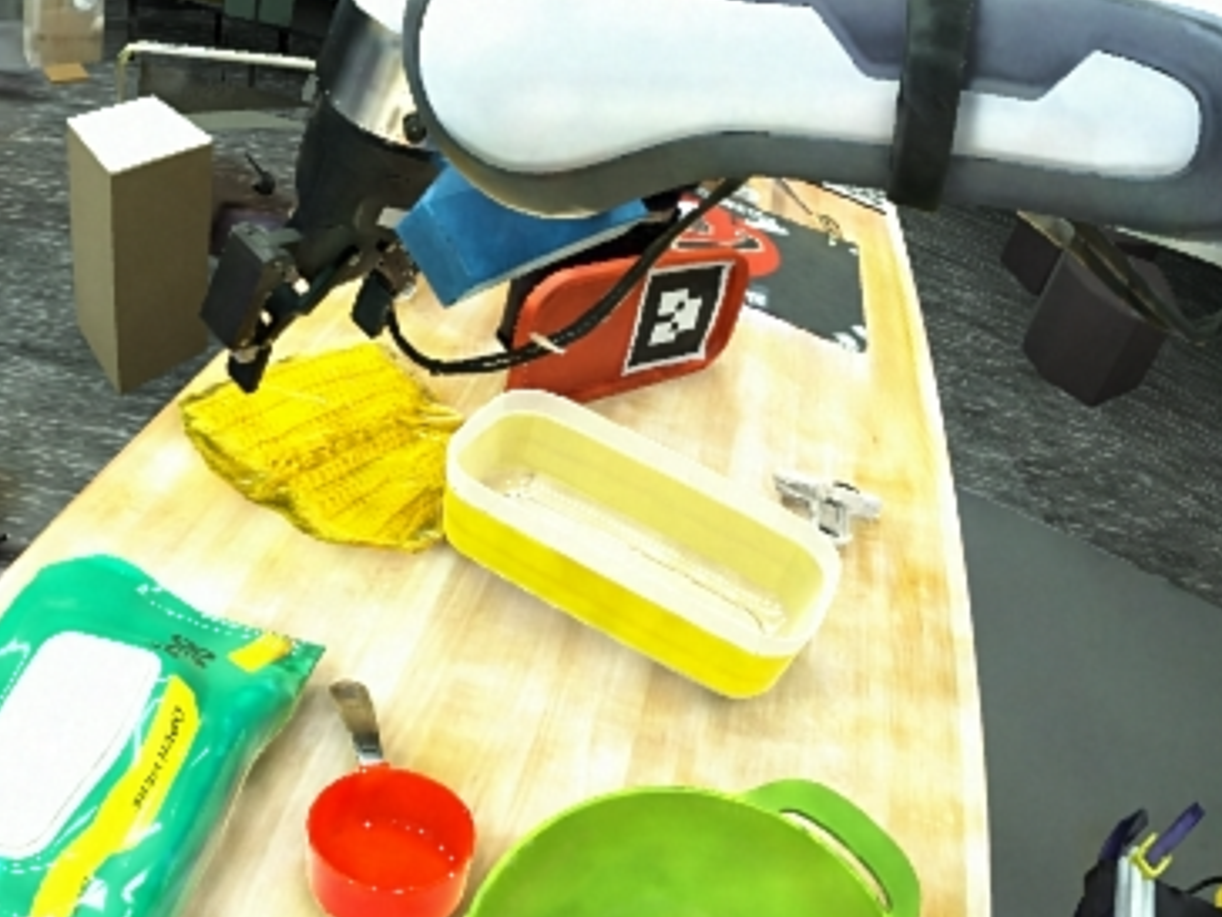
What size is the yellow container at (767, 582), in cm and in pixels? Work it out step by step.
Real size ≈ 24.5 cm
Opposite edges: (450, 444), (814, 634)
Size in the image = √((814 - 450)² + (634 - 444)²) = 411 px
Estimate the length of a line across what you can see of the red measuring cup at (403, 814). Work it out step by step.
Real size ≈ 7.2 cm
Opposite edges: (316, 799), (476, 827)
Size in the image = √((476 - 316)² + (827 - 799)²) = 162 px
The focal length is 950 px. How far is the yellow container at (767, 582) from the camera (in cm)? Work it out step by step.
Distance from the camera = focal length · real size / size in the image = 950 · 24.5 / 411 = 56.6 cm
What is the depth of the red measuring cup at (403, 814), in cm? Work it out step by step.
Distance from the camera = focal length · real size / size in the image = 950 · 7.2 / 162 = 42.2 cm
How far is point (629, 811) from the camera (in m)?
0.38
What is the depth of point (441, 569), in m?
0.57
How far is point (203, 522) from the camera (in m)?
0.57
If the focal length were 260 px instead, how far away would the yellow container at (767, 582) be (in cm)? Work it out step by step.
Distance from the camera = focal length · real size / size in the image = 260 · 24.5 / 411 = 15.5 cm
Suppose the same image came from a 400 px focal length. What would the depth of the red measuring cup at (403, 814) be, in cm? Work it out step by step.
Distance from the camera = focal length · real size / size in the image = 400 · 7.2 / 162 = 17.8 cm
